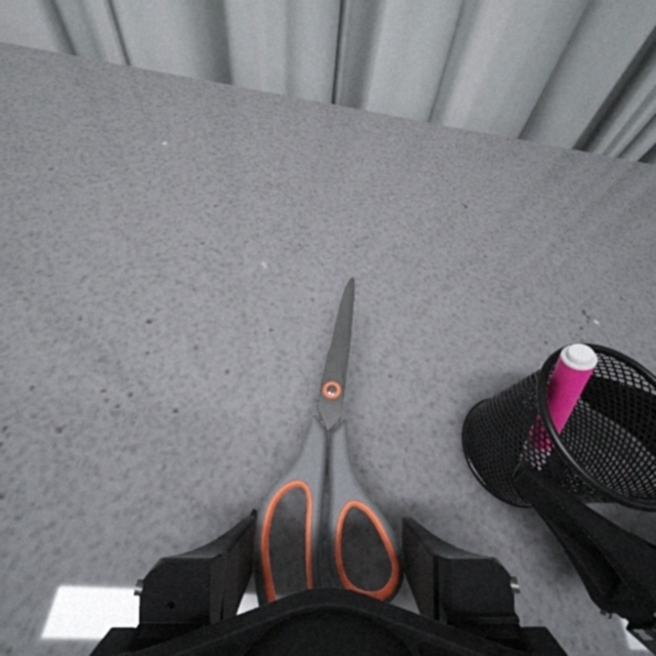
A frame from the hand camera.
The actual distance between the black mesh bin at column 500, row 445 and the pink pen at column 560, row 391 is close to six centimetres.
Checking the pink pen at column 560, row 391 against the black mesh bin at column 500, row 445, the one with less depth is the pink pen.
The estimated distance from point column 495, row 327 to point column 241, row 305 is twenty-four centimetres.
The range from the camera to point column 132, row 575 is twenty-one centimetres.
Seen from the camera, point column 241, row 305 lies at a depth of thirty-one centimetres.
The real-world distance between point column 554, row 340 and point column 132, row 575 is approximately thirty-nine centimetres.
